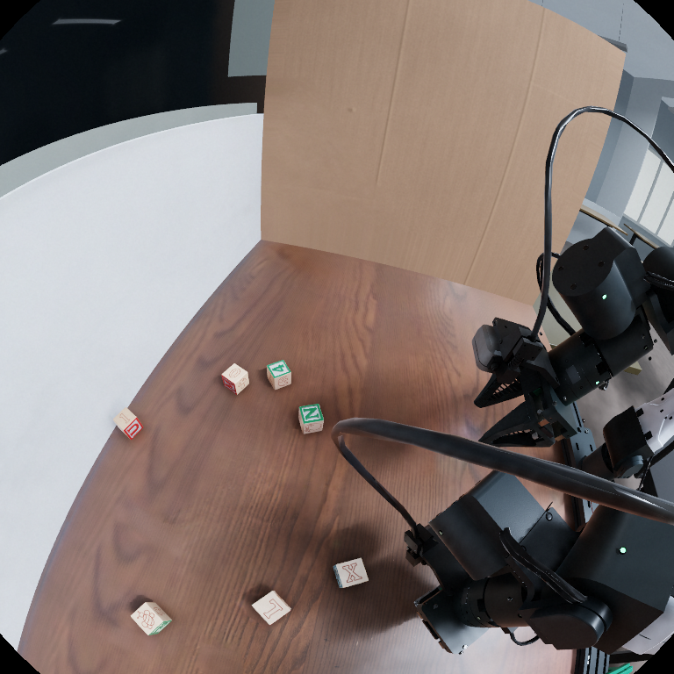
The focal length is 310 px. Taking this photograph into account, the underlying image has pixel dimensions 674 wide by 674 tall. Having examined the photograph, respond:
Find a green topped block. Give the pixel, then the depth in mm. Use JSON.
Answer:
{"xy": [276, 377], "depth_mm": 459}

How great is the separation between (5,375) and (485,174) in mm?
890

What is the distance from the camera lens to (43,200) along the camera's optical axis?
7.34 inches

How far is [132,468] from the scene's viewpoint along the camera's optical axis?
339mm

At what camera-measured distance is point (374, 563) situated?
0.301 metres

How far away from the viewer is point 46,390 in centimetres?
23.9

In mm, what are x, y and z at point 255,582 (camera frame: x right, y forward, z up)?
(-93, 268, -281)

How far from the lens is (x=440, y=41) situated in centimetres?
41.0

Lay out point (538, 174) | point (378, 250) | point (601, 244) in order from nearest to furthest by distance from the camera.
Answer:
point (601, 244), point (538, 174), point (378, 250)

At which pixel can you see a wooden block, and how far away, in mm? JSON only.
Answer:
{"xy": [125, 422], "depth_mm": 358}

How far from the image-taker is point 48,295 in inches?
8.97

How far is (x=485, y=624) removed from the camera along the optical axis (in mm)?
146

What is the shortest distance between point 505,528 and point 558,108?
31.06 inches

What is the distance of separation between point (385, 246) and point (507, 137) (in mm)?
419

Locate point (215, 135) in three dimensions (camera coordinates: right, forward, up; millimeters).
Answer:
(-223, 455, 370)

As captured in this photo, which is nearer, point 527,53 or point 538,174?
point 527,53

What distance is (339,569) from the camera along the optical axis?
0.271 metres

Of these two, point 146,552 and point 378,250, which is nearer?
point 146,552

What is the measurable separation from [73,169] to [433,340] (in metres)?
0.650
